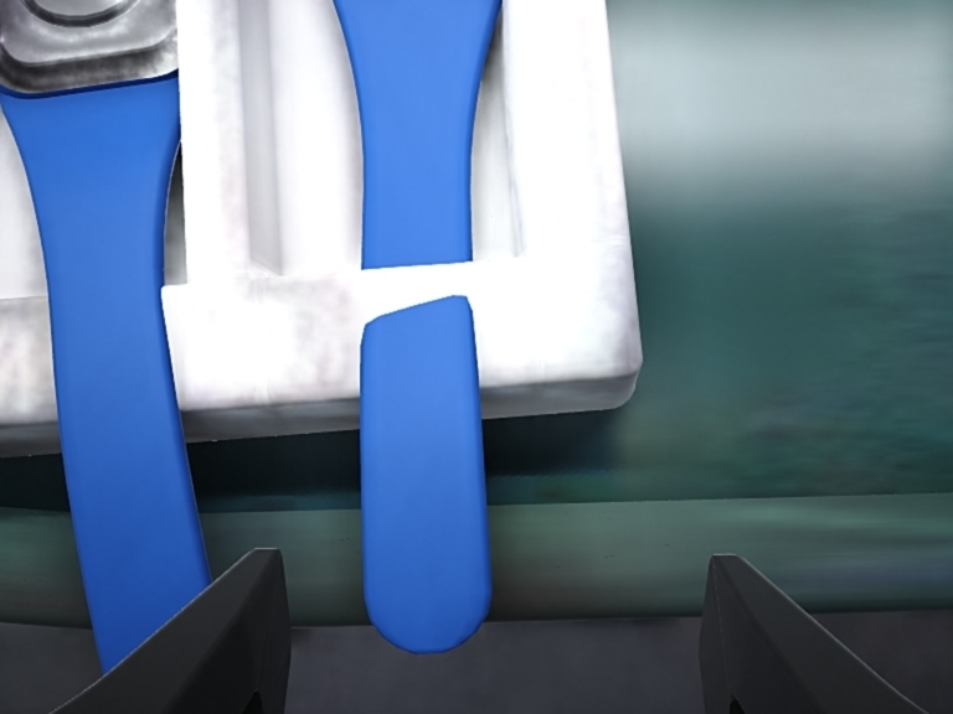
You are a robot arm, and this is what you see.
gripper has to go left to reach pixel x=102, y=361?
A) Yes
B) No
Answer: A)
How far does pixel x=582, y=320 sit from the gripper fingertips?
A) 7.2 centimetres
B) 11.1 centimetres
Answer: A)
Q: lateral offset of pixel x=518, y=305 from the end effector's fingertips.
Answer: right: 0.4 centimetres
Along the approach direction, how far is pixel x=102, y=361 past the fingertips?
A) 6.4 centimetres
B) 4.5 centimetres
C) 8.9 centimetres
D) 3.2 centimetres
Answer: A)
Need depth of pixel x=518, y=305 from the camera.
A) 4.0 centimetres
B) 18.2 centimetres
C) 8.5 centimetres
Answer: B)
